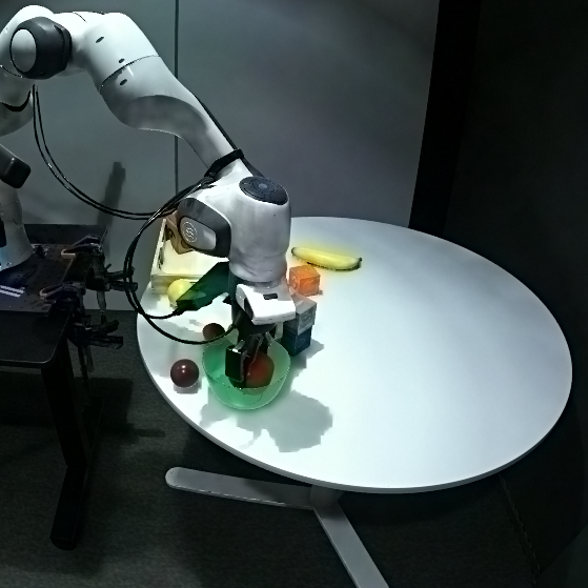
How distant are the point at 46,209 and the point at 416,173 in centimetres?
154.3

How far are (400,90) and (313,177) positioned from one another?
19.22 inches

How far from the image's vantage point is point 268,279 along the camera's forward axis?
2.544ft

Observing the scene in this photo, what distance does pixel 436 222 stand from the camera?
2.318 meters

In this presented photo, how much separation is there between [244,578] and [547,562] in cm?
88.3

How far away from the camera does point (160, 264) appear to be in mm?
1307

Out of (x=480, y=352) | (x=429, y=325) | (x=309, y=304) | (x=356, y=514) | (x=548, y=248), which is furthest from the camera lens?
(x=356, y=514)

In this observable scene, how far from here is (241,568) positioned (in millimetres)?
1404

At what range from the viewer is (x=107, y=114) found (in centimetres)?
187.9

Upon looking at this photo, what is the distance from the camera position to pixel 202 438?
5.945 ft

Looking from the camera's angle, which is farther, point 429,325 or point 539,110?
point 539,110

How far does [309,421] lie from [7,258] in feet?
2.420

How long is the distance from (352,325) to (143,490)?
912 mm

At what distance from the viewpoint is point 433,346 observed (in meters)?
1.133

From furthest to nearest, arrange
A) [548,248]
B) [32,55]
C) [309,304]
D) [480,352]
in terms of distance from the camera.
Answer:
[548,248] > [480,352] > [309,304] > [32,55]

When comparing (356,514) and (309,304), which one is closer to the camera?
(309,304)

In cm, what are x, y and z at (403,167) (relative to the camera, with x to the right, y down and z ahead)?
(45.3, -51.2, 215.3)

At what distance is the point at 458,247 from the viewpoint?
154.7 cm

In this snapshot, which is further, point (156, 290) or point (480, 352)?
point (156, 290)

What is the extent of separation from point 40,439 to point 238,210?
1.394 meters

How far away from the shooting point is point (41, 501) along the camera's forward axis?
58.33 inches

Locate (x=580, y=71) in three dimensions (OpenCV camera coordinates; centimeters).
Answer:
(79.3, -58.7, 125.0)

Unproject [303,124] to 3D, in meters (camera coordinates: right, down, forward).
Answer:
(0.040, -0.647, 2.005)
